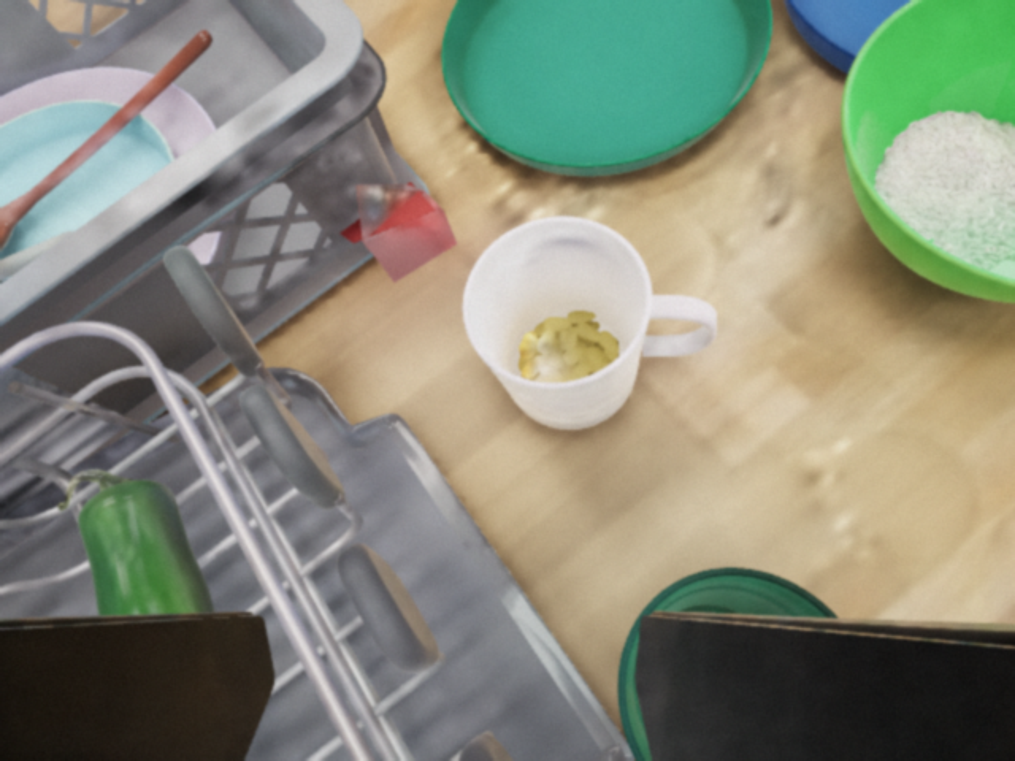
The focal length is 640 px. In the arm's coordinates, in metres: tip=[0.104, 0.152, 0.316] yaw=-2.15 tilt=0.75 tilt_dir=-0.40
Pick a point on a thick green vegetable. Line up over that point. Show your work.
Thick green vegetable: at (138, 528)
Going straight down, the gripper lands at: (573, 614)
Error right in the image ≈ -0.155 m
Error up in the image ≈ 0.031 m
Image right, in the arm's axes = (cos(yaw), sin(yaw)) = (cos(-2.15), sin(-2.15)) = (-0.547, -0.837)
Image up, in the arm's axes = (-sin(yaw), cos(yaw)) = (0.837, -0.547)
Move = error right × image right + error up × image up = -0.155 × (-0.547, -0.837) + 0.031 × (0.837, -0.547) = (0.111, 0.113) m
Goal = tip + move = (0.104, 0.152) + (0.111, 0.113) = (0.215, 0.265) m
Distance to move = √(0.111² + 0.113²) = 0.158 m
Lined up to begin with (within 0.02 m)? 0.158 ≥ 0.02, so no
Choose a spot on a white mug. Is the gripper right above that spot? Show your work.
White mug: at (587, 278)
Going straight down, the gripper lands at: (573, 614)
Error right in the image ≈ 0.014 m
Error up in the image ≈ 0.144 m
Image right, in the arm's axes = (cos(yaw), sin(yaw)) = (cos(-2.15), sin(-2.15)) = (-0.547, -0.837)
Image up, in the arm's axes = (-sin(yaw), cos(yaw)) = (0.837, -0.547)
Move = error right × image right + error up × image up = 0.014 × (-0.547, -0.837) + 0.144 × (0.837, -0.547) = (0.113, -0.090) m
Goal = tip + move = (0.104, 0.152) + (0.113, -0.090) = (0.217, 0.062) m
Distance to move = √(0.113² + (-0.090)²) = 0.144 m
Lined up (within 0.02 m)? 0.144 ≥ 0.02, so no
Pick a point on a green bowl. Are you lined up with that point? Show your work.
Green bowl: at (941, 64)
Going straight down, the gripper lands at: (573, 614)
Error right in the image ≈ 0.184 m
Error up in the image ≈ 0.246 m
Image right, in the arm's axes = (cos(yaw), sin(yaw)) = (cos(-2.15), sin(-2.15)) = (-0.547, -0.837)
Image up, in the arm's axes = (-sin(yaw), cos(yaw)) = (0.837, -0.547)
Move = error right × image right + error up × image up = 0.184 × (-0.547, -0.837) + 0.246 × (0.837, -0.547) = (0.105, -0.289) m
Goal = tip + move = (0.104, 0.152) + (0.105, -0.289) = (0.209, -0.137) m
Distance to move = √(0.105² + (-0.289)²) = 0.307 m
Lined up (within 0.02 m)? 0.307 ≥ 0.02, so no
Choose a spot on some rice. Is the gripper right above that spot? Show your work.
Rice: at (944, 176)
Going straight down, the gripper lands at: (573, 614)
Error right in the image ≈ 0.188 m
Error up in the image ≈ 0.202 m
Image right, in the arm's axes = (cos(yaw), sin(yaw)) = (cos(-2.15), sin(-2.15)) = (-0.547, -0.837)
Image up, in the arm's axes = (-sin(yaw), cos(yaw)) = (0.837, -0.547)
Move = error right × image right + error up × image up = 0.188 × (-0.547, -0.837) + 0.202 × (0.837, -0.547) = (0.066, -0.268) m
Goal = tip + move = (0.104, 0.152) + (0.066, -0.268) = (0.170, -0.116) m
Distance to move = √(0.066² + (-0.268)²) = 0.276 m
Lined up (within 0.02 m)? 0.276 ≥ 0.02, so no
